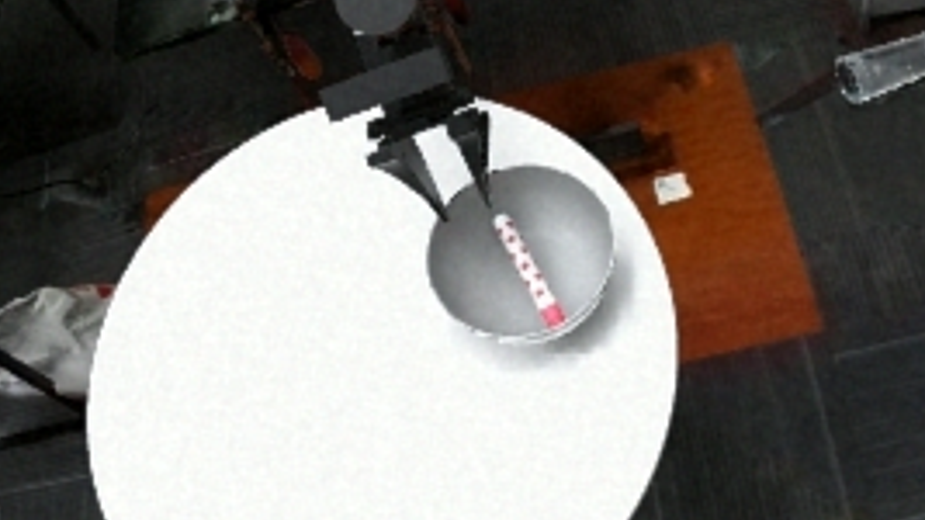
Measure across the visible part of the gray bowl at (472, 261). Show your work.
Real span ≈ 17.2 cm
Edges: (426, 253), (616, 253)
Span in the image = 616 - 426 = 190 px
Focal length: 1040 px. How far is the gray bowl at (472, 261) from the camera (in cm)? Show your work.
Depth = focal length × real span / span in the image = 1040 × 17.2 / 190 = 94.1 cm
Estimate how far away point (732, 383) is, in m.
1.619
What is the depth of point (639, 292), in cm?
93.3
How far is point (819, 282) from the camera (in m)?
1.641
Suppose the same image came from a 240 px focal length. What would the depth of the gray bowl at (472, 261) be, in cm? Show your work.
Depth = focal length × real span / span in the image = 240 × 17.2 / 190 = 21.7 cm
